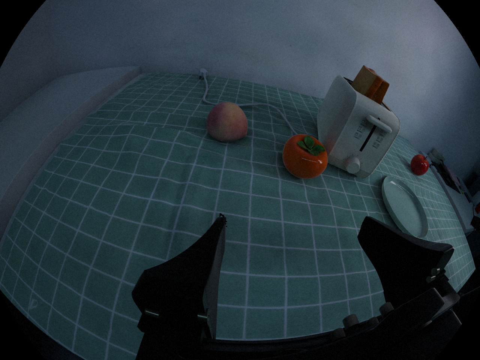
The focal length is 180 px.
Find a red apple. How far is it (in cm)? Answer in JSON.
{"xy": [421, 164], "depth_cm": 41.0}
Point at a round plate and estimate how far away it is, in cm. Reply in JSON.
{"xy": [402, 203], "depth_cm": 31.8}
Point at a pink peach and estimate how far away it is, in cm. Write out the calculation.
Position in the image: (226, 114)
Endpoints: (206, 121), (247, 121)
Span in the image = 247 - 206 = 41 px
Real span ≈ 7.3 cm
Distance = focal length · real span / span in the image = 180 · 7.3 / 41 = 32.0 cm
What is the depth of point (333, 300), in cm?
17.7
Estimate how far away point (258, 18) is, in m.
0.447
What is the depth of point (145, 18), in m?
0.421
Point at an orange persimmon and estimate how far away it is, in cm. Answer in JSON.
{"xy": [300, 148], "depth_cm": 28.6}
